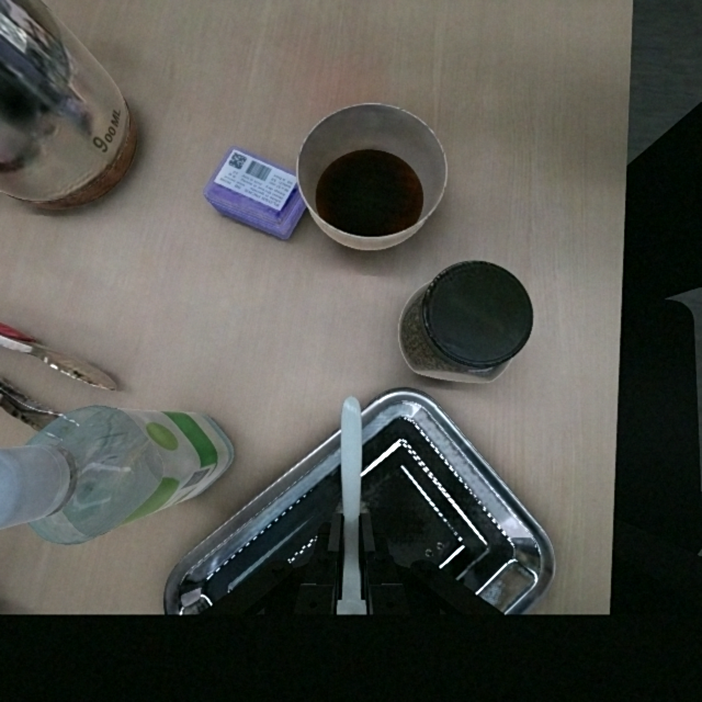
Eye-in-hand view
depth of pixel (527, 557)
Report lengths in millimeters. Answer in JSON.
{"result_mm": 239}
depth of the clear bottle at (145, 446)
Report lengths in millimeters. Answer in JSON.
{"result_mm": 166}
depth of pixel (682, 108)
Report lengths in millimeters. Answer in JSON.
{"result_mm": 1120}
